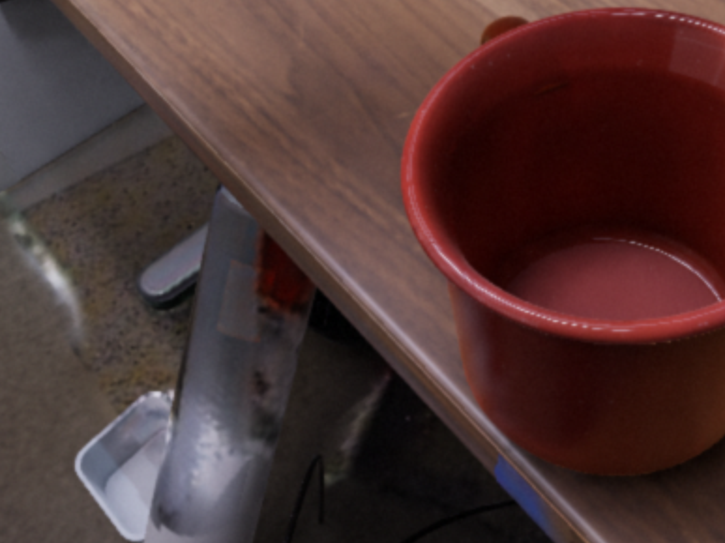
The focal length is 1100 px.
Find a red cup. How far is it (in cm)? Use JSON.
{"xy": [602, 171], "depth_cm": 29.9}
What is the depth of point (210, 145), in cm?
37.5
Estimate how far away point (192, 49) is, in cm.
40.4
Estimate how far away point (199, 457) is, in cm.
101.9
